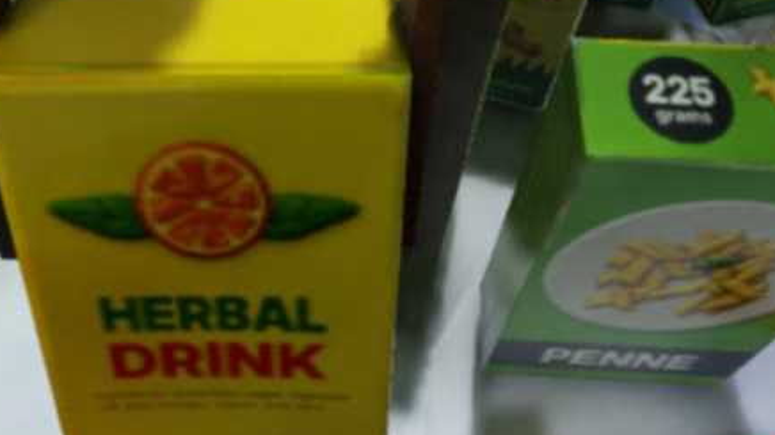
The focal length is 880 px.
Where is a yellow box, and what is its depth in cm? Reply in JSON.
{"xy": [135, 102], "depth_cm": 9.5}
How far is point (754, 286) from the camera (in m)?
0.275
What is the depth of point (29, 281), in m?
0.111
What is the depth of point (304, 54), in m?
0.096
